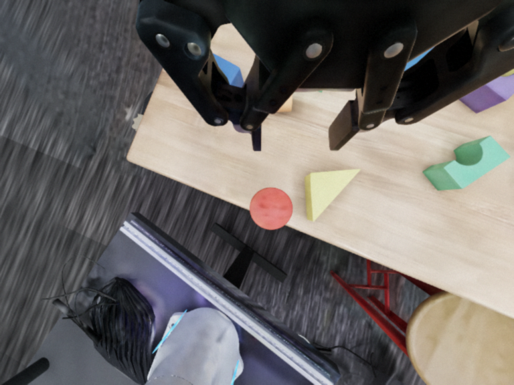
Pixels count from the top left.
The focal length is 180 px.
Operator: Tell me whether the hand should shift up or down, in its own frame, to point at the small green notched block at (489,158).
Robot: up
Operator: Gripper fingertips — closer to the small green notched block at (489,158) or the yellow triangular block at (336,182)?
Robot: the yellow triangular block
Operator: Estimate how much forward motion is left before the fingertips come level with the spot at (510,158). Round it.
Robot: 12 centimetres
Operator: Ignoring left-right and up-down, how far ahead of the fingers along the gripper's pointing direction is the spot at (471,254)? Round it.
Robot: 14 centimetres
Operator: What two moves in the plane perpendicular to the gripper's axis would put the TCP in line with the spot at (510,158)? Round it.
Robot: right: 35 centimetres; up: 3 centimetres
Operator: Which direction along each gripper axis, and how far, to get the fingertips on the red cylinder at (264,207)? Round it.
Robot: left: 3 centimetres; down: 6 centimetres; forward: 1 centimetre
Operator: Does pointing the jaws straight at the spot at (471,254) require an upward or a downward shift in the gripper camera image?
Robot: down
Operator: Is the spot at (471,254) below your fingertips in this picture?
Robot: yes
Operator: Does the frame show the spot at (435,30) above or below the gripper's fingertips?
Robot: above
